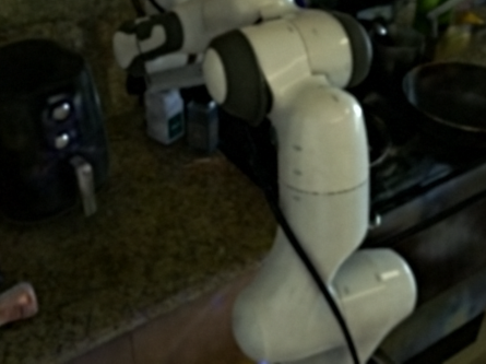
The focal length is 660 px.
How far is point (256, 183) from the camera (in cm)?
154.8
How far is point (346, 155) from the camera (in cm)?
75.2
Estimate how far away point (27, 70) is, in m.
1.31
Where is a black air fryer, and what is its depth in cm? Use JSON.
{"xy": [7, 98], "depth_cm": 123.9}
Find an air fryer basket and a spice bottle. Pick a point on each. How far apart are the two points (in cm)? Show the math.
Air fryer basket: pixel (60, 189), depth ~ 136.9 cm
Spice bottle: pixel (206, 141), depth ~ 160.1 cm
Difference across the image ~ 30.0 cm
Depth difference = 160.1 - 136.9 = 23.2 cm
Total distance = sqrt(difference across the image**2 + depth difference**2) = sqrt(30.0**2 + 23.2**2) = 37.9 cm
